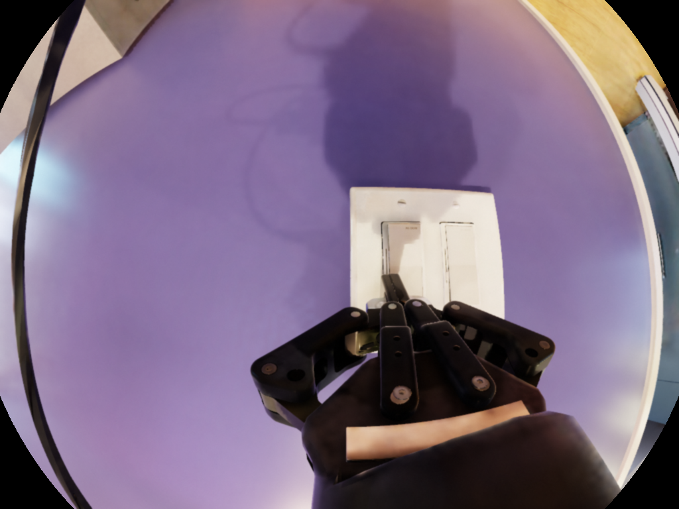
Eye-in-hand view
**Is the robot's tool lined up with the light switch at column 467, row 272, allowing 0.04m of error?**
No

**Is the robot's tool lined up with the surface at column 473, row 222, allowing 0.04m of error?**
No

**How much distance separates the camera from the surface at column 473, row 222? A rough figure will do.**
About 0.18m

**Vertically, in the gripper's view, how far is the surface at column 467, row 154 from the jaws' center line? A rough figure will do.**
0.10m up

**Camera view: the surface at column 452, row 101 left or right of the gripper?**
Right

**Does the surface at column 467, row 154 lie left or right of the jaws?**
Right

